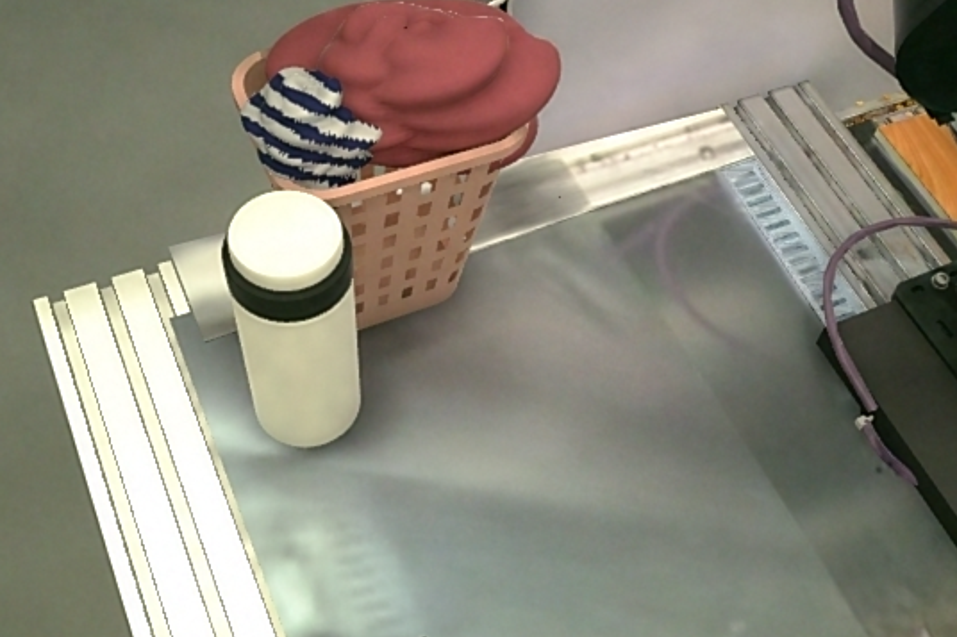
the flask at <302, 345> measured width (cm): 6.2
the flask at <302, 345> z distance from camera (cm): 59.9
